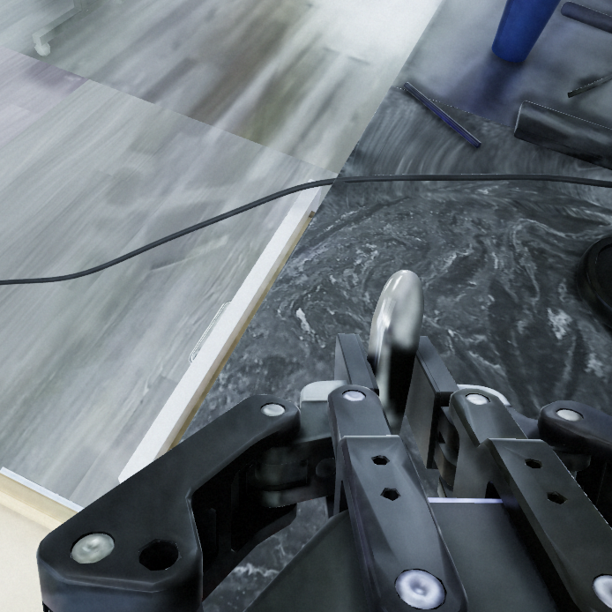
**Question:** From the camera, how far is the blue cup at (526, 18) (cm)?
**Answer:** 82.4 cm

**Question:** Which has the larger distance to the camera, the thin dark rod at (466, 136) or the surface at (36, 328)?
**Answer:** The surface at (36, 328)

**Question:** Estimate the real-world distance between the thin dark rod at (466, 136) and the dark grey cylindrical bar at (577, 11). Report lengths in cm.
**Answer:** 37.2 cm

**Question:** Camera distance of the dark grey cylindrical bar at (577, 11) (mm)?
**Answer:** 898 mm

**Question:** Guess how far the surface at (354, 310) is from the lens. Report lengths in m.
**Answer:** 0.551 m

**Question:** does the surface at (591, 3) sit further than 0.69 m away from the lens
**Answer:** Yes

